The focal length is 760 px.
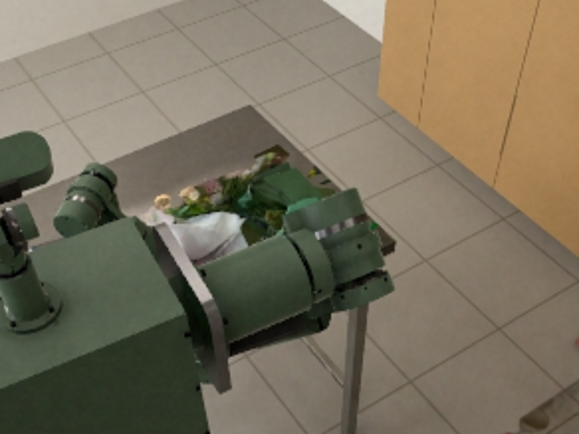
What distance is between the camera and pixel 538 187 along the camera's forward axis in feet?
9.556

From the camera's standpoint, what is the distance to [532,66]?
2721mm

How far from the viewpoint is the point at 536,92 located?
2748mm

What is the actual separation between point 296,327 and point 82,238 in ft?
0.977

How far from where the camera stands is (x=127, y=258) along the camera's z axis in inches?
34.53

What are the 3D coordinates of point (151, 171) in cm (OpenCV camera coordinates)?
(-33.6, -10.7, 188.0)

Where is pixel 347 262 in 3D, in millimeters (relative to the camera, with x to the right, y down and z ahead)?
(76, 61, 987)

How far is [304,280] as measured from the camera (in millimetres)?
953

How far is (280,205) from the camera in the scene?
5.470 feet

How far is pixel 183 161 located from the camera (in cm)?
190.5

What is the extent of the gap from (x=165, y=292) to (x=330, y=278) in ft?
0.765

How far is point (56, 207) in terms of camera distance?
179.3 centimetres

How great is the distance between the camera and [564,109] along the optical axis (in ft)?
8.745

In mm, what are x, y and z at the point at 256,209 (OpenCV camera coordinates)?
(-73, -14, 1696)
